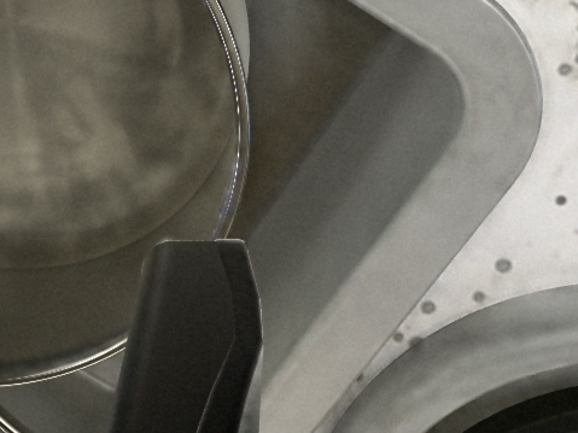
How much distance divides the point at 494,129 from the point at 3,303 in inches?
5.23

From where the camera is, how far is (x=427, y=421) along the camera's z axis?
0.976ft

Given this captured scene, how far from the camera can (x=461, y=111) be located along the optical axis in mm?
278

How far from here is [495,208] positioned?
0.945ft

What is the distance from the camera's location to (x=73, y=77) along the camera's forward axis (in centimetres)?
35.4

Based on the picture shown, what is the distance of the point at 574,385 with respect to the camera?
29.7 centimetres

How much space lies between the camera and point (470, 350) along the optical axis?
292 millimetres

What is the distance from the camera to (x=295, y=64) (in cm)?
34.9

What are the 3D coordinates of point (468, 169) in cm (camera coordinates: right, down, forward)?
(3.5, -0.9, 28.2)

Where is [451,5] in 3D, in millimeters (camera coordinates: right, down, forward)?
(30, -39, 267)

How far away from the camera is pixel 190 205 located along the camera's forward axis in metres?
0.345

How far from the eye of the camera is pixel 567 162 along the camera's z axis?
28.2 cm

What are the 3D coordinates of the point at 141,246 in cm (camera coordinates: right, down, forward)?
(-3.5, 0.7, 35.0)
